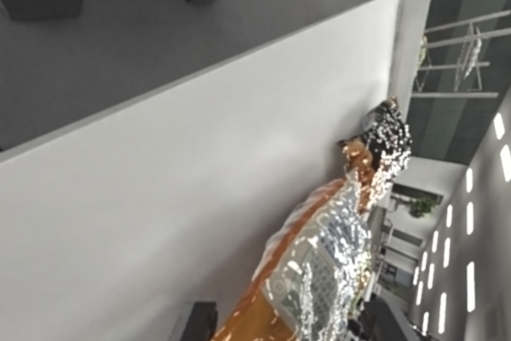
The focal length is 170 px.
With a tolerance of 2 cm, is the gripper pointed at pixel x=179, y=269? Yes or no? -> no
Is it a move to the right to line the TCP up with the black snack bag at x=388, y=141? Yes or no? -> yes
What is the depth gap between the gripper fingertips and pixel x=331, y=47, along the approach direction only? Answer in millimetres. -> Approximately 132 mm.
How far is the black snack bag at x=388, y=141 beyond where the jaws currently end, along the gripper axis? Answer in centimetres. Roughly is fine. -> Roughly 17 cm.
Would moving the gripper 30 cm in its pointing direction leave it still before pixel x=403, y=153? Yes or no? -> no
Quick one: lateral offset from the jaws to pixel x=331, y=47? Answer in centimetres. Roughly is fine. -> That's 5 cm to the right.
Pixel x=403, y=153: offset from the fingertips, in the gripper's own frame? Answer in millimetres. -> Shift 202 mm to the right, 17 mm up and 207 mm forward.
